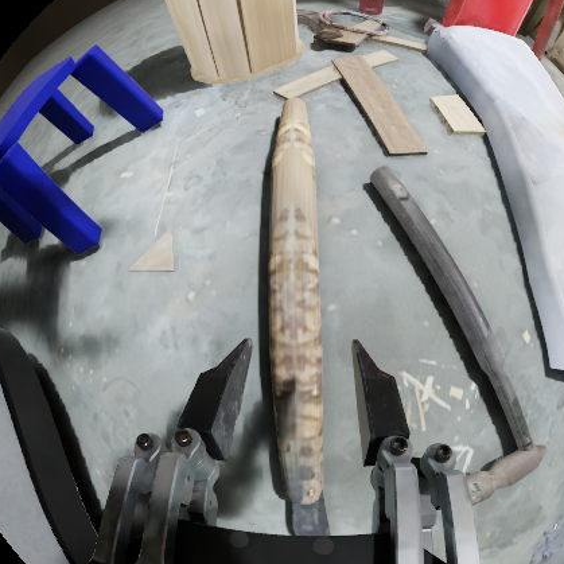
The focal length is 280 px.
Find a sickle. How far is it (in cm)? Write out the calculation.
Position in the image: (286, 290)
Edge pixels: (269, 318), (320, 316)
Size in pixels = √((320 − 269)² + (318 − 316)²) = 51 px
Physical size ≈ 3.7 cm
Depth = focal length × physical size ÷ size in pixels = 280 × 3.7 ÷ 51 = 20.3 cm
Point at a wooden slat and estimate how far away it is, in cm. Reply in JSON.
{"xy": [400, 135], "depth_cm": 26.6}
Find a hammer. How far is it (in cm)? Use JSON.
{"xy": [417, 232], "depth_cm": 22.3}
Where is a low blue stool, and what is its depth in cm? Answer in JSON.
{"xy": [43, 199], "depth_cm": 15.3}
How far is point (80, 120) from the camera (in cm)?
24.6
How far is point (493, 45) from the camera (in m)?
0.237
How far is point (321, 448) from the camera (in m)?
0.183
